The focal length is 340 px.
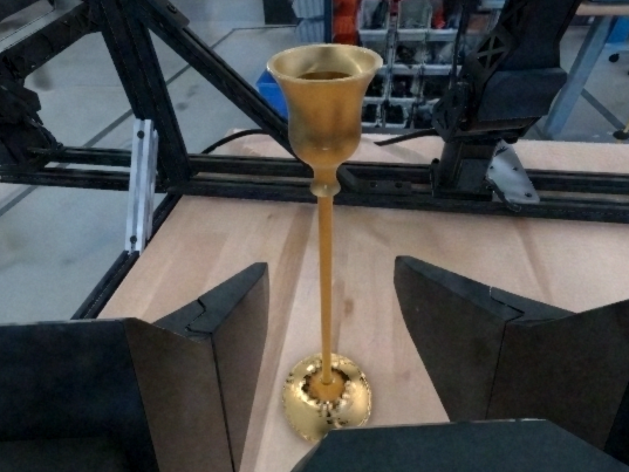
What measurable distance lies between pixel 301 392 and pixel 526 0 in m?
0.340

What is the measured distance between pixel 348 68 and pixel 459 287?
0.241 feet

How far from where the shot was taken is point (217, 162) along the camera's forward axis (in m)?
0.480

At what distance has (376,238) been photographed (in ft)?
1.272

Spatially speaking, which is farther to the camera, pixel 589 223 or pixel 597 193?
pixel 597 193

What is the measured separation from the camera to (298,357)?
0.287 meters

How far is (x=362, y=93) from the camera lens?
0.313 ft

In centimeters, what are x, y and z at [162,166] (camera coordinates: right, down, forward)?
(-19.8, -9.0, 43.8)

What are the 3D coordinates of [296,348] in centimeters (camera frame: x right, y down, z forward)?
(-1.6, 9.7, 29.3)

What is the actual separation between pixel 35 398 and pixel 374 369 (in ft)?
0.885

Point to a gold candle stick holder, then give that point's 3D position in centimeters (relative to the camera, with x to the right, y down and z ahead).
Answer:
(332, 388), at (1.2, 10.7, 24.0)

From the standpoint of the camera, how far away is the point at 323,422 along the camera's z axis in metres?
0.242

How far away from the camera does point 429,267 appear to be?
0.094 metres

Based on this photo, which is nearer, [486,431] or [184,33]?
[486,431]

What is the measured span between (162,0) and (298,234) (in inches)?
10.22

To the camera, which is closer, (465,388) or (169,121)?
(465,388)

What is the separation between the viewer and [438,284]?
0.080m

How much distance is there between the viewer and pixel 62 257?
60.91 inches
